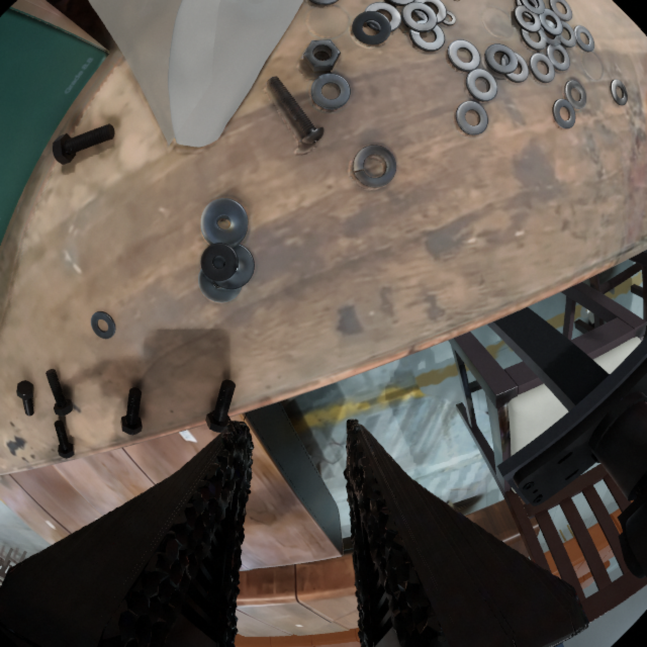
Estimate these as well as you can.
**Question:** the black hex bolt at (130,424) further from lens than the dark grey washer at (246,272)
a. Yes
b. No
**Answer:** a

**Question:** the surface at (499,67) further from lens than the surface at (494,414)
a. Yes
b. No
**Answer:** b

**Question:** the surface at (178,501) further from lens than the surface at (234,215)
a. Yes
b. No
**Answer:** b

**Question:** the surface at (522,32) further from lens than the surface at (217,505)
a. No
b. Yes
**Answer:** b

